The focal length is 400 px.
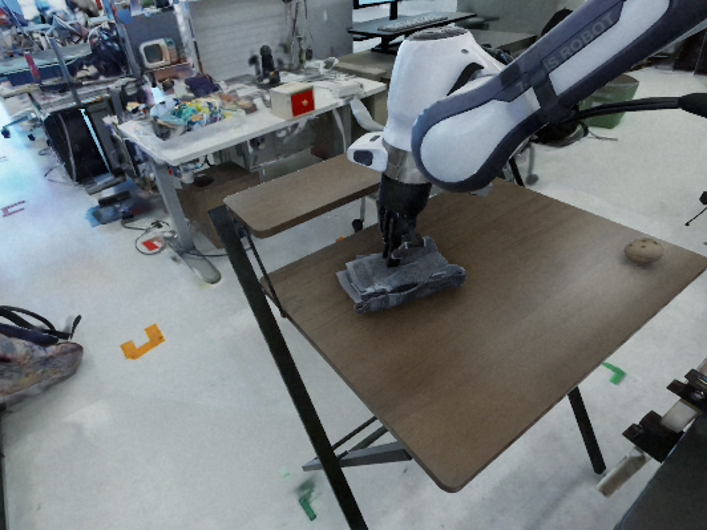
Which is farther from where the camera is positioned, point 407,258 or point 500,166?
point 407,258

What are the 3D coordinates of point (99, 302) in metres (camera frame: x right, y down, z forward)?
(-1.151, 0.168, 1.684)

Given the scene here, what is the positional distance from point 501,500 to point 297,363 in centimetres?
72.2

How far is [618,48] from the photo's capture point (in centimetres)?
32.5

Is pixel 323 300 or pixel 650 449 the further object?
pixel 323 300

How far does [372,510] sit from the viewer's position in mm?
1074

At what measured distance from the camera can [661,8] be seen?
0.31 m

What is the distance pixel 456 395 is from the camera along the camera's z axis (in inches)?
21.27

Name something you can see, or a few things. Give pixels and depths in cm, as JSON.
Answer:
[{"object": "grey towel", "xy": [386, 283], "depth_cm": 65.0}, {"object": "beige spotted ball", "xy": [638, 254], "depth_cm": 72.3}]

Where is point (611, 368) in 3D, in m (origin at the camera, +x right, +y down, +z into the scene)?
(0.834, 0.340, 1.444)

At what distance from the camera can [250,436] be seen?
1220mm

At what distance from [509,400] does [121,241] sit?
7.007 feet

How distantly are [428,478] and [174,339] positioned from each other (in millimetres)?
1028

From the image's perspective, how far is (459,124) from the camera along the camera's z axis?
0.39m

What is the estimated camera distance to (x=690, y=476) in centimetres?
40.1

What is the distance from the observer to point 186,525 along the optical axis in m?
1.02

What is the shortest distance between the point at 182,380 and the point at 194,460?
0.31 meters

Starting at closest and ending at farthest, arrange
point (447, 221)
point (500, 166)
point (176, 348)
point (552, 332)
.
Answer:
1. point (500, 166)
2. point (552, 332)
3. point (447, 221)
4. point (176, 348)
